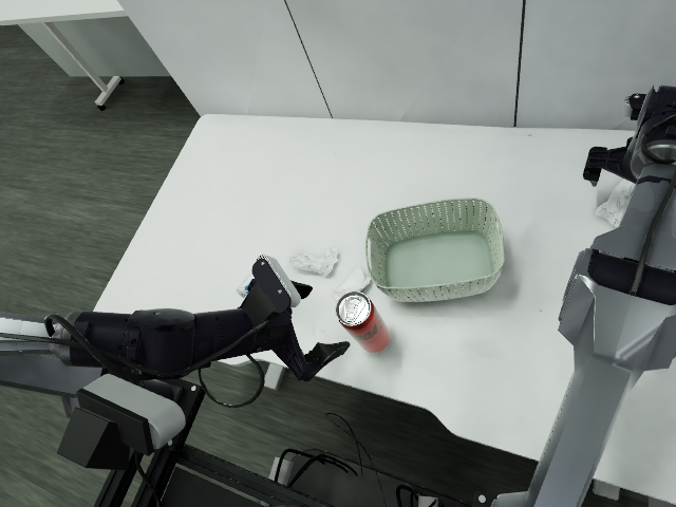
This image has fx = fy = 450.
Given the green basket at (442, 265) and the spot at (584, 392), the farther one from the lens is the green basket at (442, 265).
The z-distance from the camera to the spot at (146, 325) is 0.450m.
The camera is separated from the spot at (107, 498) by 0.773m.
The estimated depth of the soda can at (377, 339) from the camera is 0.705m.
